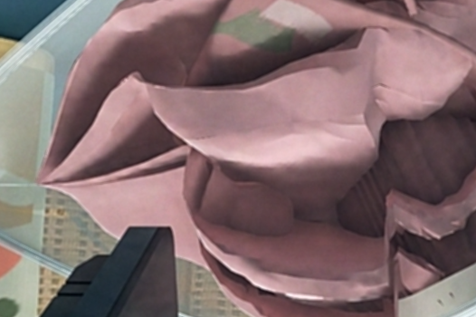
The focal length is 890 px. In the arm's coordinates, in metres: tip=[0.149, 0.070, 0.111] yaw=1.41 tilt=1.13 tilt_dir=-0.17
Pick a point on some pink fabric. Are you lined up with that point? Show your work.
Pink fabric: pixel (340, 48)
Spot straight below the gripper: (343, 141)
Error right in the picture ≈ 0.000 m
Error up in the picture ≈ 0.006 m
Picture right, in the arm's axes = (cos(yaw), sin(yaw)) = (cos(1.41), sin(1.41)) = (0.160, 0.987)
Picture up, in the arm's axes = (-sin(yaw), cos(yaw)) = (-0.987, 0.160)
Move = error right * picture right + error up * picture up = 0.000 * (0.160, 0.987) + 0.006 * (-0.987, 0.160) = (-0.006, 0.001) m
Goal = tip + move = (0.149, 0.070) + (-0.006, 0.001) = (0.143, 0.071) m
Distance to move = sqrt((-0.006)^2 + 0.001^2) = 0.006 m
Lined up (within 0.02 m)? 0.006 < 0.02, so yes
